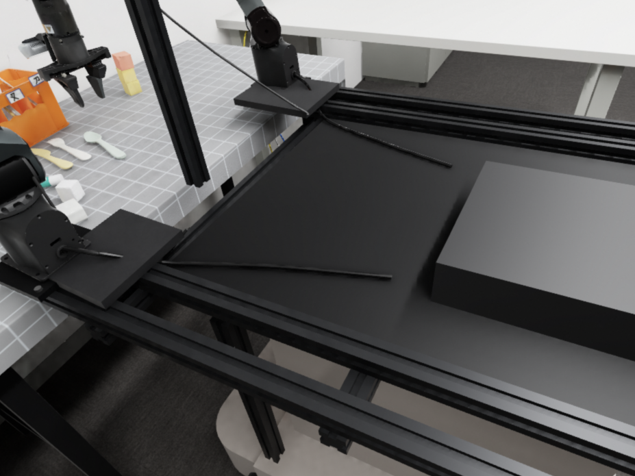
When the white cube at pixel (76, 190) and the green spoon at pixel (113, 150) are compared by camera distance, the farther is the green spoon.
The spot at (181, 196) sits 824 millimetres from the camera.
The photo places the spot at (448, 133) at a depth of 815 millimetres.
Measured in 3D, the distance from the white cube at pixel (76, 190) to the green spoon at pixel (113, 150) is 164 millimetres.
